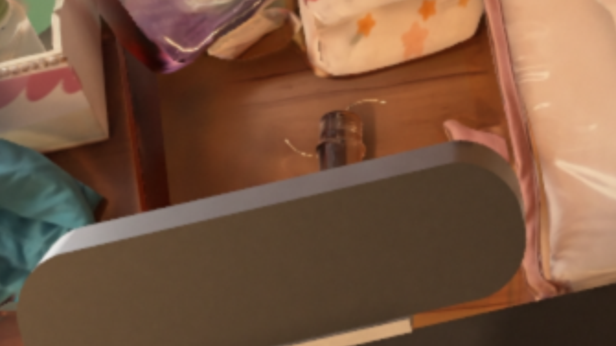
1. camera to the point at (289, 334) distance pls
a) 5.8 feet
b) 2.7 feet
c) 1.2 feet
b
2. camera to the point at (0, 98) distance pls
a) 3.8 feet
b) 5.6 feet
b
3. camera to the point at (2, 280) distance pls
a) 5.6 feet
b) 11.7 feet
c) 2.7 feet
a
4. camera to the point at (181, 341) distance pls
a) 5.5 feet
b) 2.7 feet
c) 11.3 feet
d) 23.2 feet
b
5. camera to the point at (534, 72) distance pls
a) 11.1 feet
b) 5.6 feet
b
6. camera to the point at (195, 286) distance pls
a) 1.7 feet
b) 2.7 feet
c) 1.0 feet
b
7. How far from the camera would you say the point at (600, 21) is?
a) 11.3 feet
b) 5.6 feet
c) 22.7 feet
b
